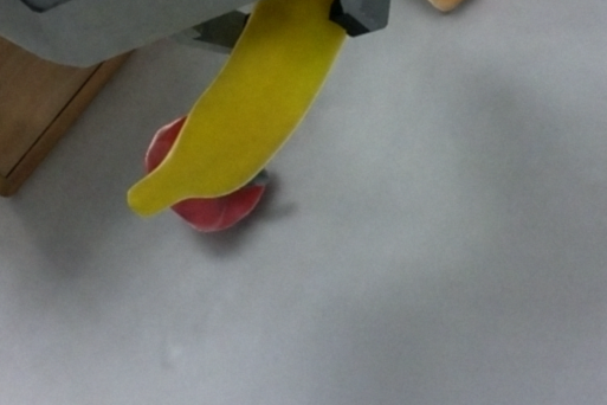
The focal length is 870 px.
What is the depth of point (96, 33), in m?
0.35
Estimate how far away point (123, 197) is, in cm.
64.1
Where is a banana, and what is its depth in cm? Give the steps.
Location: (284, 64)
Endpoints: (212, 83), (290, 136)
Size in the image = sqrt((290 - 212)^2 + (136 - 83)^2) = 94 px
Real size: about 3.6 cm
Depth = focal length * real size / size in the image = 870 * 3.6 / 94 = 33.3 cm
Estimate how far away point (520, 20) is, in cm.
46.6
